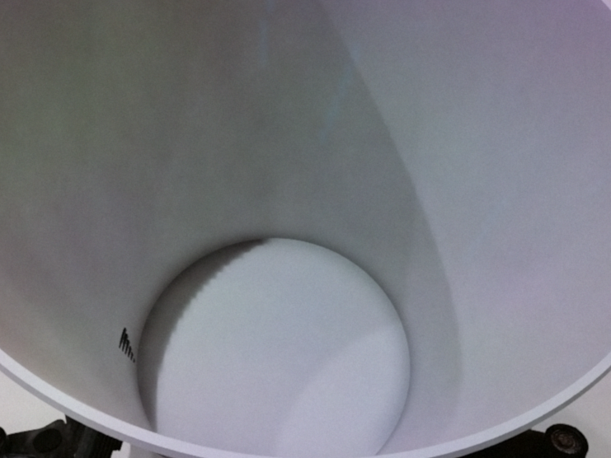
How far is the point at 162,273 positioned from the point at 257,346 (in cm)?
2.8

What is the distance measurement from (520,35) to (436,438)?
0.204ft

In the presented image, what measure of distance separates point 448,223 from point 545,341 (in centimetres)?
4.8

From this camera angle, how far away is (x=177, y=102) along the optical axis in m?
0.119

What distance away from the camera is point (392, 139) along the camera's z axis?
127 mm

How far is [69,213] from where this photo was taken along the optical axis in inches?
4.17

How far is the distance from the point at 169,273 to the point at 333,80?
2.43 inches

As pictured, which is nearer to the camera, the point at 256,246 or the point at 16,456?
the point at 16,456

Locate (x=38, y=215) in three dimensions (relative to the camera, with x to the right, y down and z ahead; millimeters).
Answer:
(-40, -2, 96)

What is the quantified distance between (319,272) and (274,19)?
0.219ft

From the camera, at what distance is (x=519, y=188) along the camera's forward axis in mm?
104

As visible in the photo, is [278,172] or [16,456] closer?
[16,456]

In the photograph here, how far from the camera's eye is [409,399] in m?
0.139

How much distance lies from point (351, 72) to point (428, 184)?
27 mm

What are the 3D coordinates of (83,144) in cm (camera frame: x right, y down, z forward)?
(-3.7, -1.4, 10.6)

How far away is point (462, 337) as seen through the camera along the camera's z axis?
118 millimetres

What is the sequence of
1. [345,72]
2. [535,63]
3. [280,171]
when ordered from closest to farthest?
[535,63] → [345,72] → [280,171]

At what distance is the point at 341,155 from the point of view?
0.137m

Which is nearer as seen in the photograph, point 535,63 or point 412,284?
point 535,63

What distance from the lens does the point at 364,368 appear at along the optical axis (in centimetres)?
14.5

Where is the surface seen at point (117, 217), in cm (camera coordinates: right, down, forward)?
(-3.7, -0.2, 12.2)

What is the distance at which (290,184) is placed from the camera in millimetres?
147

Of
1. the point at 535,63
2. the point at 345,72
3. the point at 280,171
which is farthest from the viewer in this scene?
the point at 280,171
